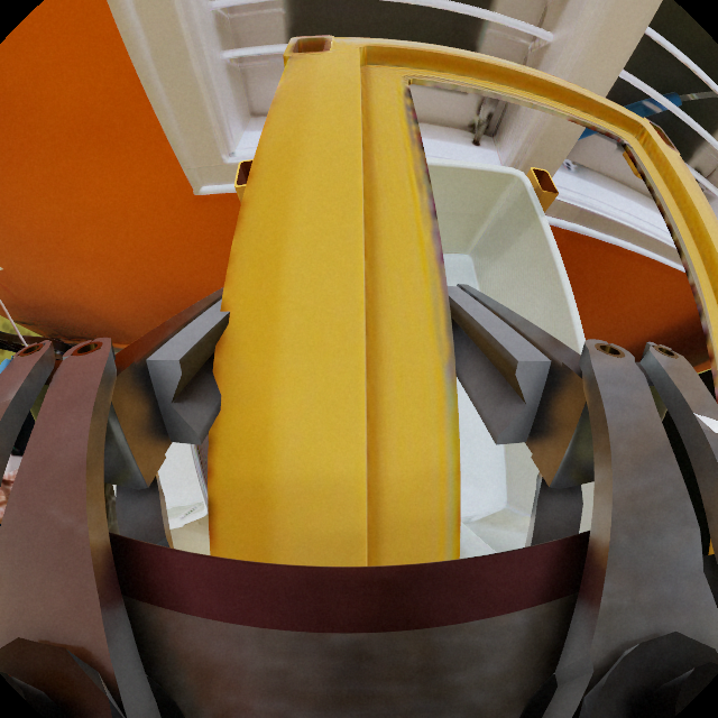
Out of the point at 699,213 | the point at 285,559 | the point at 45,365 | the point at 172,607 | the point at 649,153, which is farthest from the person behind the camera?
the point at 649,153

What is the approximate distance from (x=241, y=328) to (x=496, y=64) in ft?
0.68

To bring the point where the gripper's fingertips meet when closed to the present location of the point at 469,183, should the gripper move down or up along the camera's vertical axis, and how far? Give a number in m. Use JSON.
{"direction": "up", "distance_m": 0.144}

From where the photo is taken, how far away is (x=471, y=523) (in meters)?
0.28

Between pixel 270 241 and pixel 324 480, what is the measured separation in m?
0.06

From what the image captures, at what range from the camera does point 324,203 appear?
0.291 feet

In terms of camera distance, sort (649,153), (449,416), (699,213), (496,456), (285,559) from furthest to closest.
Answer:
(496,456) > (649,153) > (699,213) > (449,416) > (285,559)

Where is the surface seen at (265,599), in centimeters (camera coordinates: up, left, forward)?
(-1.6, 0.6, 1.7)

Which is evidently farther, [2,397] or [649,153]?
[649,153]

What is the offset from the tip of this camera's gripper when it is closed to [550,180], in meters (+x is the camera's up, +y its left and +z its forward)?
(0.153, -0.188, 0.128)

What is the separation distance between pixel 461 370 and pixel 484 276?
11.50 inches

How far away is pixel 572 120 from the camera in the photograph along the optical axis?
0.14 meters

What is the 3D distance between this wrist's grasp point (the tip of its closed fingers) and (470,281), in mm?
281

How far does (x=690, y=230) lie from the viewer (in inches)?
4.72

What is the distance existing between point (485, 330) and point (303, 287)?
4.5cm

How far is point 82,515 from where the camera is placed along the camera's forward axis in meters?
0.01

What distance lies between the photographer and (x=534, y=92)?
0.14 meters

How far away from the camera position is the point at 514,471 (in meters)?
0.29

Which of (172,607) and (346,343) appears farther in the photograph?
(346,343)

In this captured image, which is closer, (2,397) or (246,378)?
(2,397)

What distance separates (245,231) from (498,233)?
0.29 meters

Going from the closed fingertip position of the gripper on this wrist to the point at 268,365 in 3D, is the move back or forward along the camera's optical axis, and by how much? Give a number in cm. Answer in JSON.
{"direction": "back", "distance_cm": 4.3}

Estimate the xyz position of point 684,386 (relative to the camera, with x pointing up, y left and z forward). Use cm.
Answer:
(-0.4, -5.0, 3.3)

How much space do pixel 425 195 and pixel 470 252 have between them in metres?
0.28

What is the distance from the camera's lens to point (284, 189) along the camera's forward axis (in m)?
0.09

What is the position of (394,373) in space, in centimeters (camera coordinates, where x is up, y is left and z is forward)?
(-0.4, -1.0, 9.0)

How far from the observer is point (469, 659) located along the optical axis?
1.3cm
